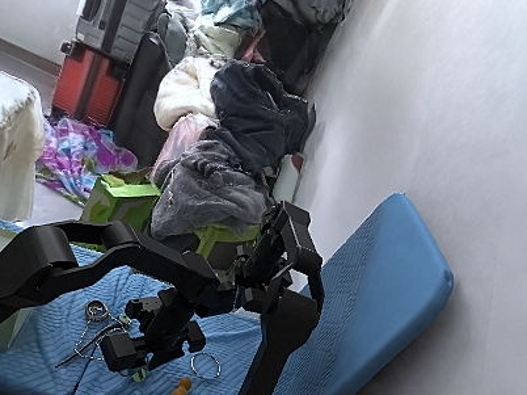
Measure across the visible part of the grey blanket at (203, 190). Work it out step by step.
Actual size ≈ 39.7 cm
Edges: (157, 190), (268, 190)
Size in pixels = 268 - 157 = 111 px
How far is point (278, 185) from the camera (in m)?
1.567
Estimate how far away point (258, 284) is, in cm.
90.6
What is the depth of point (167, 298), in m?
0.694
